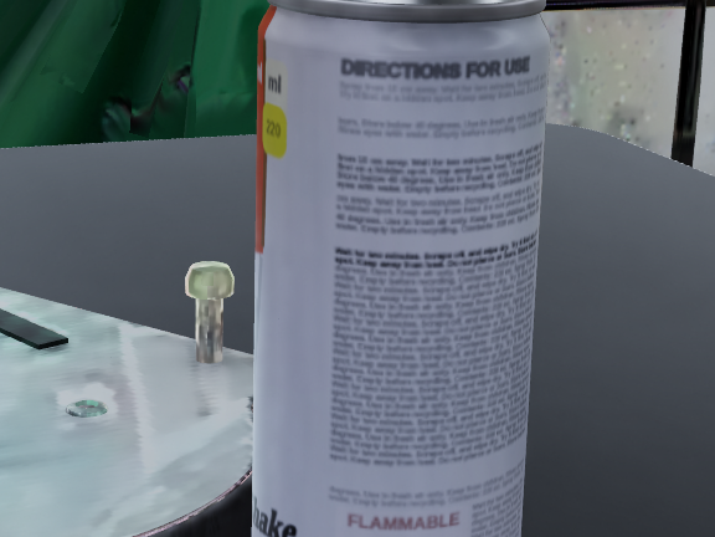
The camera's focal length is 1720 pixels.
Pixel x=16, y=424 is at a depth of 42.3 cm.
The z-distance from the camera to pixel x=562, y=342 is 56.7 cm.
Of pixel x=397, y=313 and pixel x=179, y=291, the one in front from the camera's view is pixel x=397, y=313.
Pixel x=267, y=233 lies at roughly 30.8 cm from the camera.
Pixel x=423, y=114 appears at a camera distance of 28.7 cm.
The distance between the lens and pixel x=147, y=307 is 59.0 cm.
